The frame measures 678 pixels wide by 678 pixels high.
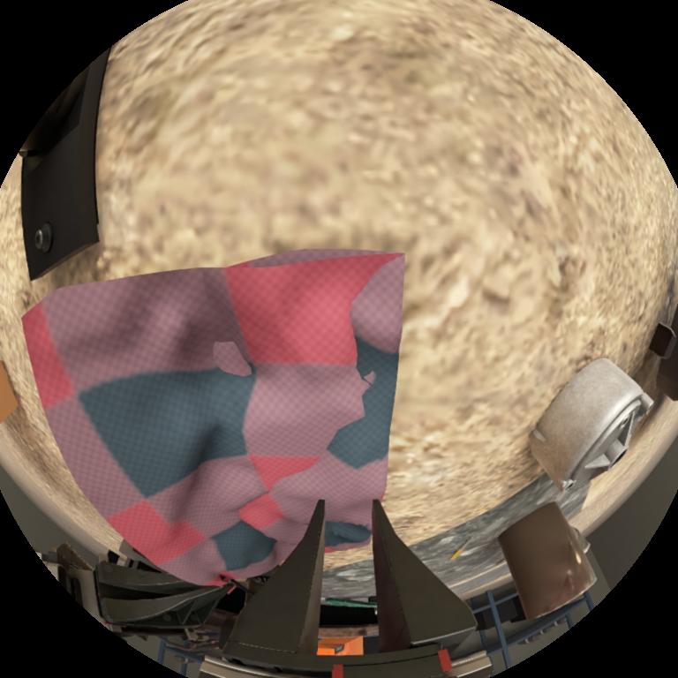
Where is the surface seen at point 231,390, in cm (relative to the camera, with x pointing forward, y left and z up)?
(10.7, 4.8, -2.3)

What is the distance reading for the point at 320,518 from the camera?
93 mm

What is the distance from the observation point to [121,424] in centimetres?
6.4

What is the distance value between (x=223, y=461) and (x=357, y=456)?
71 millimetres

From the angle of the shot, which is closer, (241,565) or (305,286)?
(305,286)

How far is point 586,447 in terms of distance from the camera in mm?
94

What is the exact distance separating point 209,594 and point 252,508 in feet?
0.387

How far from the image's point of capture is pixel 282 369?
10.3 cm

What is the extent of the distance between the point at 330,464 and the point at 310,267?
94 millimetres

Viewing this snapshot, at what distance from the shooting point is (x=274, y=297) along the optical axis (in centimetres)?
8.6

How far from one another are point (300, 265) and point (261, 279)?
0.045 feet

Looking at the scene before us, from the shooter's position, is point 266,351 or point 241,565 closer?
point 266,351

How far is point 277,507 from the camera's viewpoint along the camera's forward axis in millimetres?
133

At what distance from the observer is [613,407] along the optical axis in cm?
8.7

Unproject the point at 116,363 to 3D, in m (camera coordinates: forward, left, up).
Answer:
(0.064, 0.076, -0.008)

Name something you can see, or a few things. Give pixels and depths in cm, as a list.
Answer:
- brown metal tube [546, 529]: 19.1 cm

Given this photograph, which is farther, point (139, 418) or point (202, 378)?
point (202, 378)

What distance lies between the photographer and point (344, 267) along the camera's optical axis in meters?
0.088
